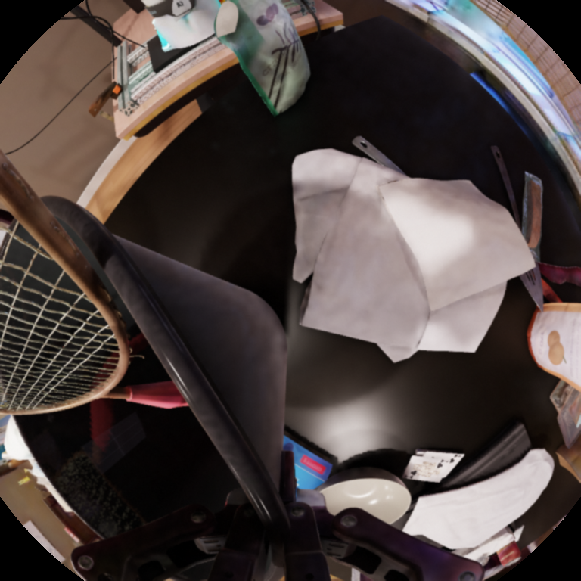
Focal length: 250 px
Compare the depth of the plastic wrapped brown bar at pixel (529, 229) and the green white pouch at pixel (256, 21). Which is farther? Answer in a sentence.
The more distant is the plastic wrapped brown bar.
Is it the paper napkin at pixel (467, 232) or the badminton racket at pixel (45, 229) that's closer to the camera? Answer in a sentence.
The badminton racket is in front.
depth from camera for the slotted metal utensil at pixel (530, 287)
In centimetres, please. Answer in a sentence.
I'd estimate 23.7 centimetres.
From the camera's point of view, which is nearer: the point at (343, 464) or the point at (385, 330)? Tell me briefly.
The point at (385, 330), by the look of it.
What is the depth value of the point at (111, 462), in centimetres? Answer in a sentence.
That's 16.7 centimetres.
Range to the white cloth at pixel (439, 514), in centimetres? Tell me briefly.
About 25.5 centimetres.
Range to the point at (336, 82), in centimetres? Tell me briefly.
About 29.7 centimetres.
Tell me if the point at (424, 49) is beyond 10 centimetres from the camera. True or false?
True
